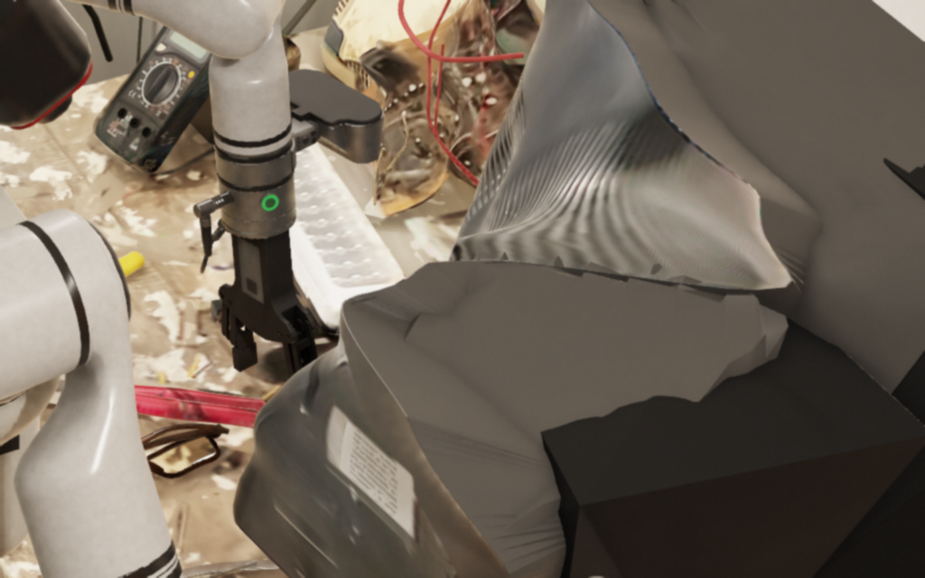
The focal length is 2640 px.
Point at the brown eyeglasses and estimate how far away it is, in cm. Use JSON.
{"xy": [182, 449], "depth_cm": 206.3}
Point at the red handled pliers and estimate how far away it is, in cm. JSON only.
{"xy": [170, 398], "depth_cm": 206.9}
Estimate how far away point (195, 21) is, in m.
1.827
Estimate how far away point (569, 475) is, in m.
1.548
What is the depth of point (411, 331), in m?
1.607
